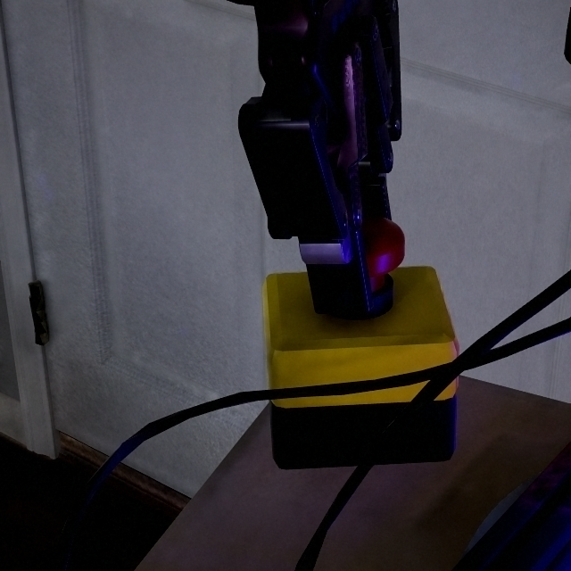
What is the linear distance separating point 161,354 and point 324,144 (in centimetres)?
155.5

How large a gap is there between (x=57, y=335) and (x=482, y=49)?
0.923 m

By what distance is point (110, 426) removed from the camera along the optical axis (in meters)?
2.184

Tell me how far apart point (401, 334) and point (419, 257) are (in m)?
1.102

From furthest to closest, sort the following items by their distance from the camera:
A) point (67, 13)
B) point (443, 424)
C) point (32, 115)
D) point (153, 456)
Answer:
point (153, 456) > point (32, 115) > point (67, 13) > point (443, 424)

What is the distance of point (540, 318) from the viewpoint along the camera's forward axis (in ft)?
5.240

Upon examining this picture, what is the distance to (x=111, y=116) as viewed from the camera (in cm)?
186.0

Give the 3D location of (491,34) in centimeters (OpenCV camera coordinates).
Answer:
(20.5, -25.0, 145.8)

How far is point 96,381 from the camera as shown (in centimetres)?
215.1

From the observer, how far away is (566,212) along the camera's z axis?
4.973 ft

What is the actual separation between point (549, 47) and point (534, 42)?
16 millimetres

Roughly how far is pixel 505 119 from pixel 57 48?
2.109ft

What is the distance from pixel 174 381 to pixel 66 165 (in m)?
0.339

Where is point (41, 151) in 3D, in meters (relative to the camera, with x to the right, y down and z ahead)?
(-0.330, -0.182, 1.978)

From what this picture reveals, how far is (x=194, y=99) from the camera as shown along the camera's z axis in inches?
69.14

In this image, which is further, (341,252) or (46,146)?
(46,146)

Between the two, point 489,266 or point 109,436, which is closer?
point 489,266

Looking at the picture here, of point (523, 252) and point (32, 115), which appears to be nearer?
point (523, 252)

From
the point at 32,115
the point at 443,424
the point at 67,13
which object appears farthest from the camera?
the point at 32,115

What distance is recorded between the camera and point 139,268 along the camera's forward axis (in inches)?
77.53

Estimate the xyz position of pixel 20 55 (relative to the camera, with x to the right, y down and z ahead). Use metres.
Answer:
(-0.346, -0.300, 1.912)

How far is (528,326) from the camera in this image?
160.7 centimetres

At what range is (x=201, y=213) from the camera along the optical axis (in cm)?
184.3
